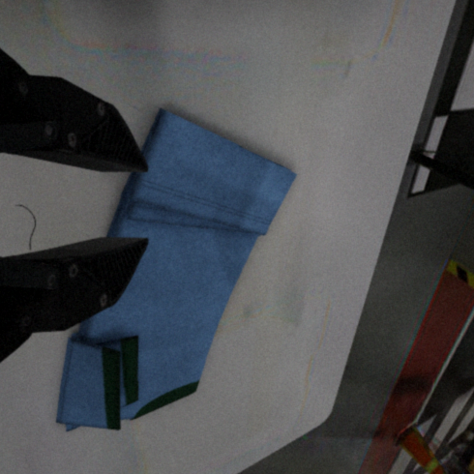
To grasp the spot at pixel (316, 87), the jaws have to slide right.
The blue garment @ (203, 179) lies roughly 0.134 meters from the fingertips.
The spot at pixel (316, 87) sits 0.358 meters from the camera.
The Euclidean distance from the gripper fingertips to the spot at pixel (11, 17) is 0.146 meters.
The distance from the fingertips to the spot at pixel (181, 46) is 0.153 meters.
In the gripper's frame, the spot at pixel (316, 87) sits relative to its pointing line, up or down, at 0.119 meters up.
